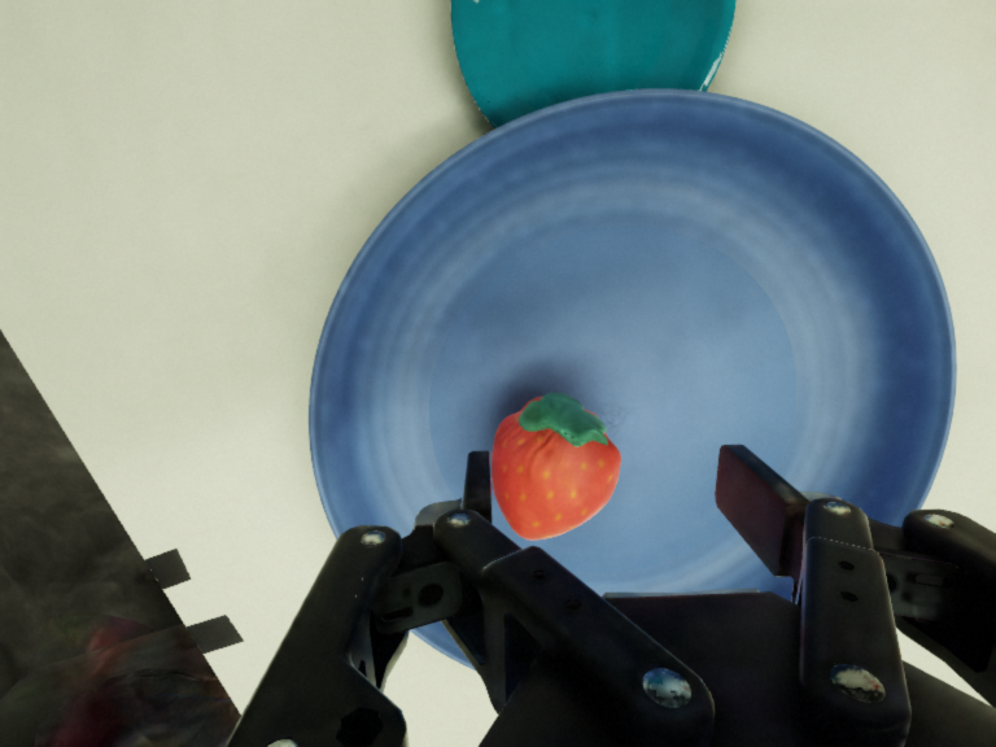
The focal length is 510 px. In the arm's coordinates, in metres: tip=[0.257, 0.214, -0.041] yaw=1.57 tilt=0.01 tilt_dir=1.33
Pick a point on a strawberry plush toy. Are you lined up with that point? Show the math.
Strawberry plush toy: at (564, 481)
Where the gripper would land: (588, 442)
Error right in the picture ≈ -0.009 m
Error up in the picture ≈ -0.012 m
Picture right, in the arm's axes = (cos(yaw), sin(yaw)) = (cos(1.57), sin(1.57)) = (0.001, 1.000)
Picture up, in the arm's axes = (-sin(yaw), cos(yaw)) = (-1.000, 0.001)
Move = error right * picture right + error up * picture up = -0.009 * (0.001, 1.000) + (-0.012) * (-1.000, 0.001) = (0.012, -0.009) m
New position = tip + move = (0.257, 0.214) + (0.012, -0.009) = (0.269, 0.205) m
Distance to move = sqrt(0.012^2 + (-0.009)^2) = 0.015 m
Lined up (within 0.02 m)? 0.015 < 0.02, so yes
